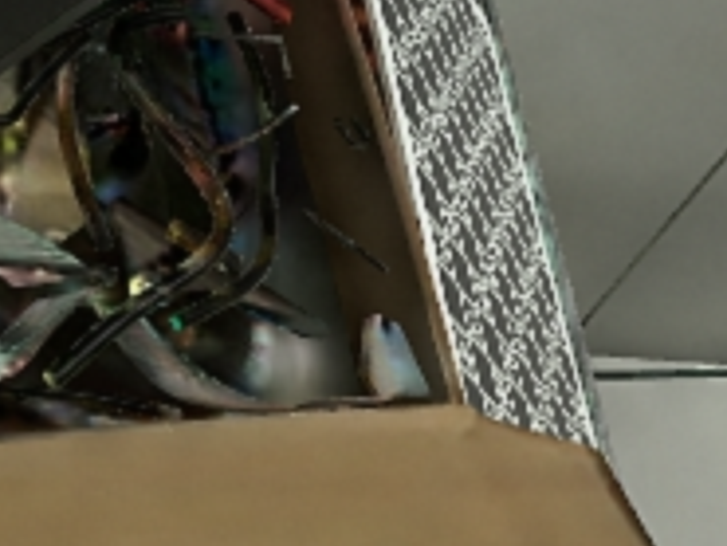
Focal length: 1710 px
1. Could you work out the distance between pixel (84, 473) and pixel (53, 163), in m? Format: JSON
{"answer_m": 0.097}
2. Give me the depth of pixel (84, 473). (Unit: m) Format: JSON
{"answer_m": 0.412}
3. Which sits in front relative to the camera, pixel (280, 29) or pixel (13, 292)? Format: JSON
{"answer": "pixel (13, 292)"}
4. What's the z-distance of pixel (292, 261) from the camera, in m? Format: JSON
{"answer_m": 0.519}
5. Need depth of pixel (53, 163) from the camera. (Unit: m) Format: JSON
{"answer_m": 0.466}
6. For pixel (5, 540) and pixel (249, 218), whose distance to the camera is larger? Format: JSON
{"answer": "pixel (249, 218)"}
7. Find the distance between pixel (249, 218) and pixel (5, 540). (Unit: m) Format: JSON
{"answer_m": 0.152}
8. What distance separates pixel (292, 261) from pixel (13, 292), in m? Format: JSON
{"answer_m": 0.087}
